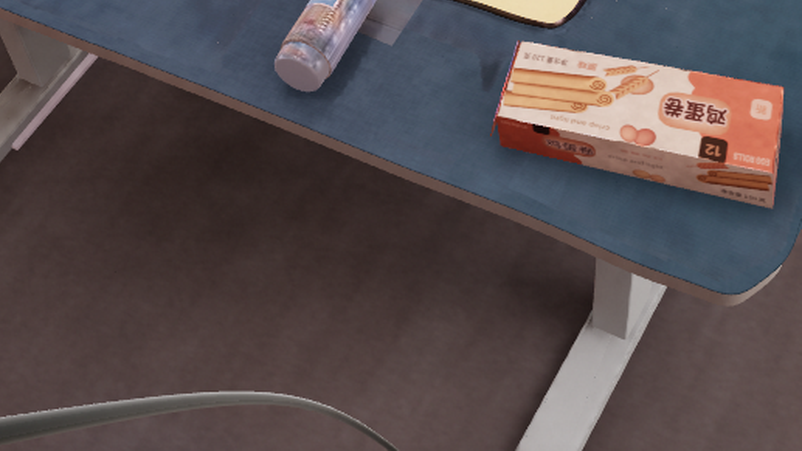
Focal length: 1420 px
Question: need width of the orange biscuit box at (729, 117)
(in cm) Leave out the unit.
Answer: 9.7

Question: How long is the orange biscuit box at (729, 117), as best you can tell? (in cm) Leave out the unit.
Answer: 22.9

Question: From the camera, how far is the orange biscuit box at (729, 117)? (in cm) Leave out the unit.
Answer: 116.4

